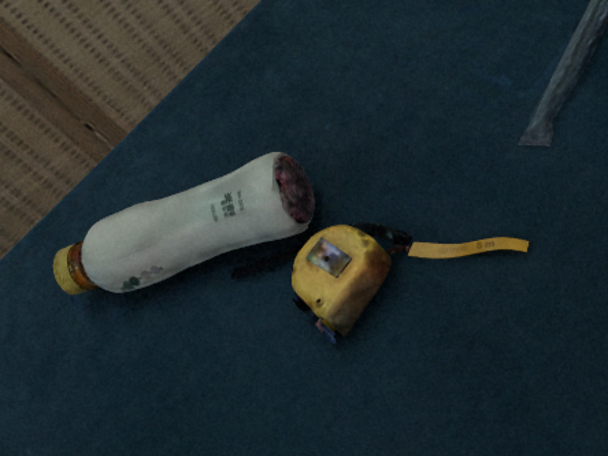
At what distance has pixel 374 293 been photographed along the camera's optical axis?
635mm

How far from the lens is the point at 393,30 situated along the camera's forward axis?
779 millimetres

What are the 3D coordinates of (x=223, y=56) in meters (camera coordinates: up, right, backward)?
(0.169, -0.079, -0.891)

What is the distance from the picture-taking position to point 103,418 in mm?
714

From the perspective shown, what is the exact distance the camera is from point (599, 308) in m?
0.55

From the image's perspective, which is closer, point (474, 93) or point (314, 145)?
point (474, 93)

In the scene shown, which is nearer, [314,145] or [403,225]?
[403,225]

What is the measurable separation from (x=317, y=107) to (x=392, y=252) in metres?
0.19

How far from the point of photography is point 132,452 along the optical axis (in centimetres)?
68.1

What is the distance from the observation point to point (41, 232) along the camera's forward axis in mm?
888

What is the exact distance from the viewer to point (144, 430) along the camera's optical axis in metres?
0.69

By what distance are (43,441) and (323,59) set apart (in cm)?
38.6

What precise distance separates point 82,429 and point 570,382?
14.76 inches

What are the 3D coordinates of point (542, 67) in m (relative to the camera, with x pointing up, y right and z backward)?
(0.120, 0.180, -0.667)

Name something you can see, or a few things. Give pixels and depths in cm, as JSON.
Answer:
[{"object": "white bottle", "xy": [175, 226], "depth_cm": 70.1}, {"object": "thin translucent strip", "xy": [563, 86], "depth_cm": 63.3}, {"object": "yellow tape measure", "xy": [353, 259], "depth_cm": 62.4}]

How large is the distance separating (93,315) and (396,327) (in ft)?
0.95

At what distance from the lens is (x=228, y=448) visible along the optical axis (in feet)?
2.09

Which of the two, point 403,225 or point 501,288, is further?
point 403,225
